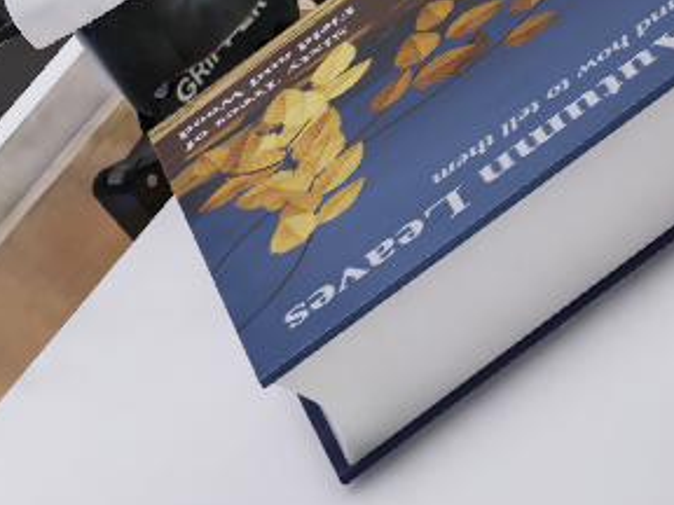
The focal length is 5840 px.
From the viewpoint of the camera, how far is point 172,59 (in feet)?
7.039

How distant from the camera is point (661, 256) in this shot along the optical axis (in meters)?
1.804

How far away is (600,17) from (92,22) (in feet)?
1.109

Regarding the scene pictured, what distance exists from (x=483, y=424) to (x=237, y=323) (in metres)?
0.096

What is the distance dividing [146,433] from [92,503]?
3.3 centimetres

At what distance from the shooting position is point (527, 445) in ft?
5.777

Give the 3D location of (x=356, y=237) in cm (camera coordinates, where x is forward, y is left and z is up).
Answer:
(183.5, -0.6, 0.5)

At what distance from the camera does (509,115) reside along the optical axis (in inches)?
72.30

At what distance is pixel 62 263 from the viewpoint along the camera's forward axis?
2362 millimetres

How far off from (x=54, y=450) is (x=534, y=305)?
0.231 m

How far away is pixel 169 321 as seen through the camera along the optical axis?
199.0 cm

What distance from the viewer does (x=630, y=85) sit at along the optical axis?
179.8 cm

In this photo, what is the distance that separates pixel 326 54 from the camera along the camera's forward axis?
1970 millimetres

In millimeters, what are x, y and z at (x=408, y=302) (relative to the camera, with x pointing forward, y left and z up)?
(1796, -22, -15)
